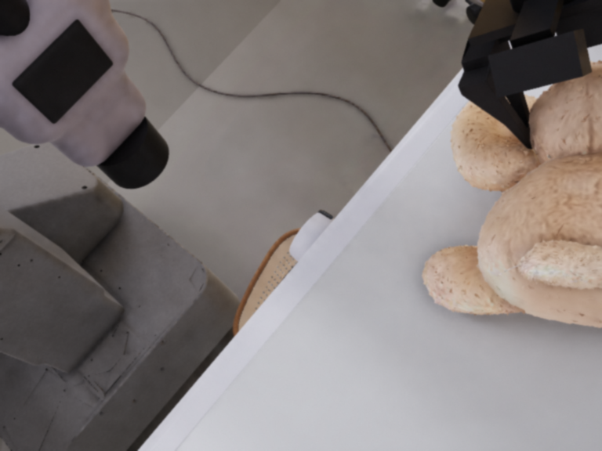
[INFO] far object pixel (396, 365) vs pixel (271, 229): pixel (271, 229)
[INFO] far object pixel (11, 141) vs pixel (150, 131): pixel (11, 141)
[INFO] far object pixel (571, 168) vs pixel (341, 12): pixel (341, 12)
[INFO] dist pixel (450, 50) to pixel (150, 131): 0.86 m
[INFO] pixel (450, 50) distance from lens: 1.67 m
[INFO] real distance pixel (571, 168) to pixel (341, 12): 1.52 m
[INFO] pixel (396, 365) distance from pixel (11, 141): 1.76 m
